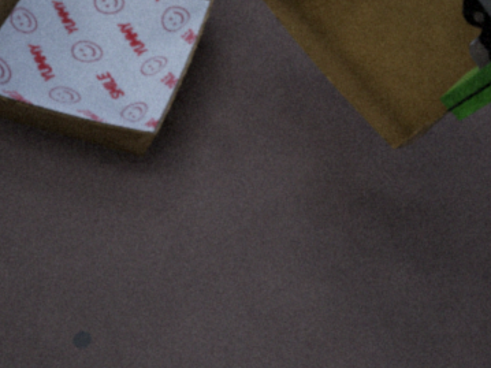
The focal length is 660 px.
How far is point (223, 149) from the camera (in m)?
0.416
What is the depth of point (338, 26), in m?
0.380
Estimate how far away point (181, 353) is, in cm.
33.2
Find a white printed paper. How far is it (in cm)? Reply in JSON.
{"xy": [96, 59], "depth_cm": 43.2}
